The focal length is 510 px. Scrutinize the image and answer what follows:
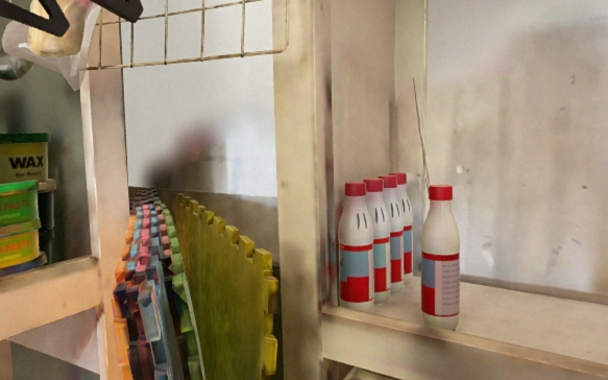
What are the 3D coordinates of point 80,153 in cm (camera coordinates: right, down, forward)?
(-31.8, -5.2, 72.0)

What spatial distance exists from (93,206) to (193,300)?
0.244m

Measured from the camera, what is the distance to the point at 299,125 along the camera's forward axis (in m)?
0.515

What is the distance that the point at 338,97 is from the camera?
22.98 inches

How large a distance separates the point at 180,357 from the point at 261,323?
80mm

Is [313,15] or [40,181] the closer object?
[313,15]

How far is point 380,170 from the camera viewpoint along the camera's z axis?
68.7cm

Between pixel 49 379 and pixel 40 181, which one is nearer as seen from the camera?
pixel 40 181

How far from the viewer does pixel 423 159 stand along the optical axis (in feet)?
2.309

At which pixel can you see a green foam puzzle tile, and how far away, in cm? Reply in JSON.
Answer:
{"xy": [180, 276], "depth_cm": 41.6}

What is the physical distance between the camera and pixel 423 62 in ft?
2.263

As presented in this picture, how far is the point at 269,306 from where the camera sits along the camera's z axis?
0.465 m

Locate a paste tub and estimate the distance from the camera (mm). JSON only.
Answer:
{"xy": [23, 247], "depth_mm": 587}

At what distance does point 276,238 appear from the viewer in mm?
874

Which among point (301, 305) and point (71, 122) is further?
point (71, 122)

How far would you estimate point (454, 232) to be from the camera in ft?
1.723

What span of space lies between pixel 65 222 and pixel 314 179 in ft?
1.472

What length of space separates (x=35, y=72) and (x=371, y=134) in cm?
51.6

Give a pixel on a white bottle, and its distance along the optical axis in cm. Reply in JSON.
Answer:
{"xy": [438, 230], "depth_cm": 52.4}

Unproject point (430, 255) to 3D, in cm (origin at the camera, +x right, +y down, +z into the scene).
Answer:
(13.1, 6.8, 53.1)
